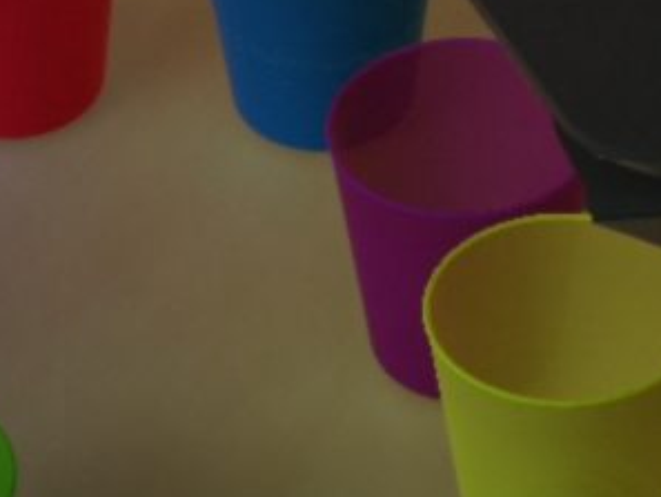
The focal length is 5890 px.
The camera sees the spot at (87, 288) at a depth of 1.72 metres.
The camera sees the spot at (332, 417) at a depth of 1.68 metres.
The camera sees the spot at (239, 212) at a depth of 1.74 metres.
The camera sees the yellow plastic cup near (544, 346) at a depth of 1.64 metres.
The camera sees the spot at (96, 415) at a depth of 1.68 metres.
